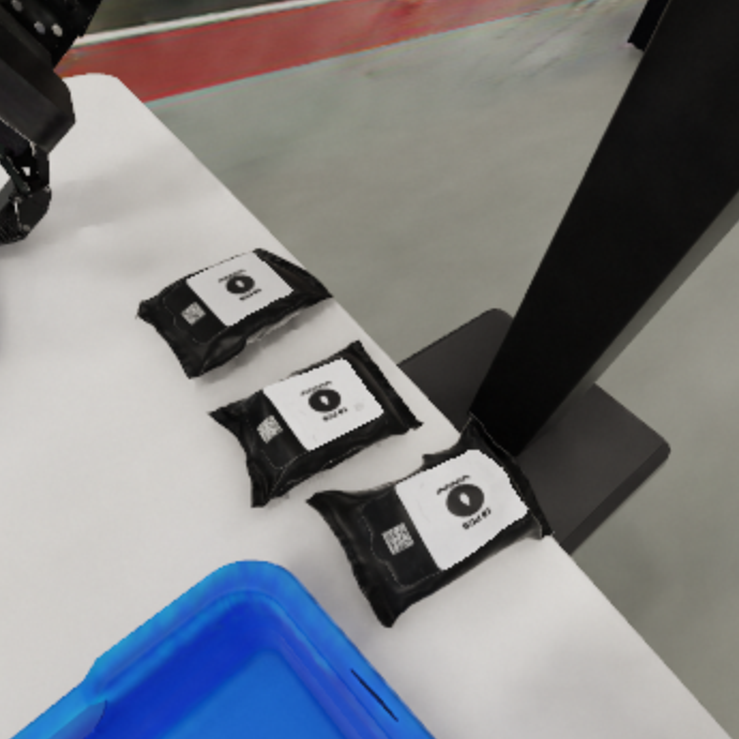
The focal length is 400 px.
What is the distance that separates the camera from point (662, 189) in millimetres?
467

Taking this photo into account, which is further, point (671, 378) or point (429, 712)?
point (671, 378)

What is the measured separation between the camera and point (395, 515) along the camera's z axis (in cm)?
21.3

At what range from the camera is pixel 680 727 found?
18.1 cm

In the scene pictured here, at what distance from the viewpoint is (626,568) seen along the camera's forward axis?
3.088ft

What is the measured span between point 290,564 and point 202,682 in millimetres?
75

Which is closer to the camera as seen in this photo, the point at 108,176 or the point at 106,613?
the point at 106,613

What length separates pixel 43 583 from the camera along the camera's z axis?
0.698ft

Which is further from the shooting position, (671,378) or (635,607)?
(671,378)

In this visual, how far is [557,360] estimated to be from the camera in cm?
65.2

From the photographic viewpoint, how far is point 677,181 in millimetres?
454

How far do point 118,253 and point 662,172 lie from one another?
21.42 inches

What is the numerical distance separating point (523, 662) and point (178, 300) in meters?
0.337

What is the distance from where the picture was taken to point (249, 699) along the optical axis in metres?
0.178

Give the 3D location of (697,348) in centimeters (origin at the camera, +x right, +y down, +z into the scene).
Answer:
(115.9, -2.0, 146.6)

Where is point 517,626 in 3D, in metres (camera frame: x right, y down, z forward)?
(0.088, 0.157, 0.210)

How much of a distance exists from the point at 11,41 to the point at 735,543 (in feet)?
5.052

